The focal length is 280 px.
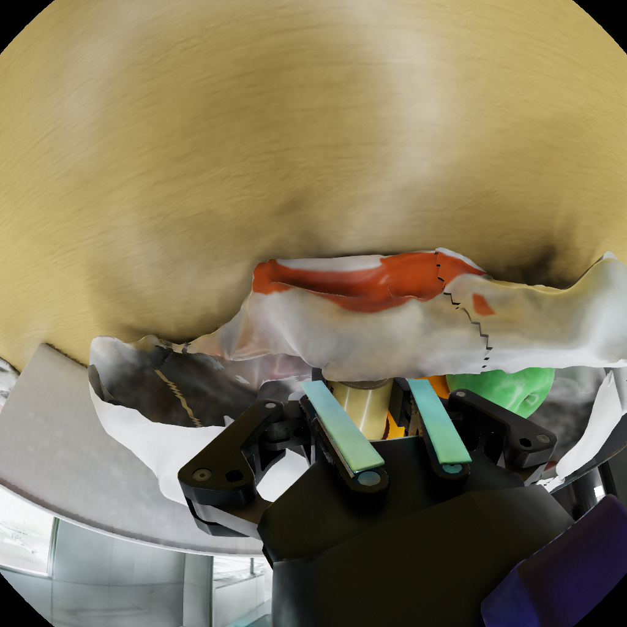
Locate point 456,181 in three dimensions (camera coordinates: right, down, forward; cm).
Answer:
(7.1, -6.5, 11.6)

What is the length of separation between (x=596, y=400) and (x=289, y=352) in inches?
8.45

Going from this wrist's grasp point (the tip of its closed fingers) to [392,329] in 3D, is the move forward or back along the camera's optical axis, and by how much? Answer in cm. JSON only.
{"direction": "back", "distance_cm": 4.9}

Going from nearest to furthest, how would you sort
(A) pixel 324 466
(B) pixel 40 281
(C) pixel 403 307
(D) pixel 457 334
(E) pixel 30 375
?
(A) pixel 324 466 < (D) pixel 457 334 < (C) pixel 403 307 < (B) pixel 40 281 < (E) pixel 30 375

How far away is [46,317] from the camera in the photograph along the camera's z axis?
175 millimetres

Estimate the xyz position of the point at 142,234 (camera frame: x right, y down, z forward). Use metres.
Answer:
(-0.095, -0.044, 0.132)

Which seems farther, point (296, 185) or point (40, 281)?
point (40, 281)

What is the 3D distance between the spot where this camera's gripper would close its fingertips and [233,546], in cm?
24.4

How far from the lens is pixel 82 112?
7.7 centimetres

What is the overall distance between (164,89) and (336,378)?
5.81 inches

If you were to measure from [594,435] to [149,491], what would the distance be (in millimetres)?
384

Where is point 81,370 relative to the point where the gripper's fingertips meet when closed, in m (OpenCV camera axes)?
(-0.267, 0.019, 0.050)

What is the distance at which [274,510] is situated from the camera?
6.1cm

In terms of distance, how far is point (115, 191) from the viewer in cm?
11.2

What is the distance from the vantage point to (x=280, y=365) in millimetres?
189

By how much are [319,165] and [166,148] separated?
0.236 feet

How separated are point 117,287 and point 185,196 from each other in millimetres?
88

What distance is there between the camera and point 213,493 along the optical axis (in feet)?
0.212

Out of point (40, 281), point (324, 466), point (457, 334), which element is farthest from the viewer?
point (40, 281)

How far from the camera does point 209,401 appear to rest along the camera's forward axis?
0.693 feet

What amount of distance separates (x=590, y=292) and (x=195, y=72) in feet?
0.621

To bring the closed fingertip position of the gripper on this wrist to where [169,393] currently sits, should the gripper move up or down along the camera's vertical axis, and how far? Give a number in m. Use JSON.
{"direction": "down", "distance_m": 0.026}

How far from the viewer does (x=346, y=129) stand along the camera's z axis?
101mm

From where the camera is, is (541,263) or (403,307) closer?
(403,307)

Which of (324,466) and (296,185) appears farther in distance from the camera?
(296,185)

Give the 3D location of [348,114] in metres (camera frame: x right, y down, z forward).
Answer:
(0.015, -0.083, 0.096)

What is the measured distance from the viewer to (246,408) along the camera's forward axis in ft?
0.672
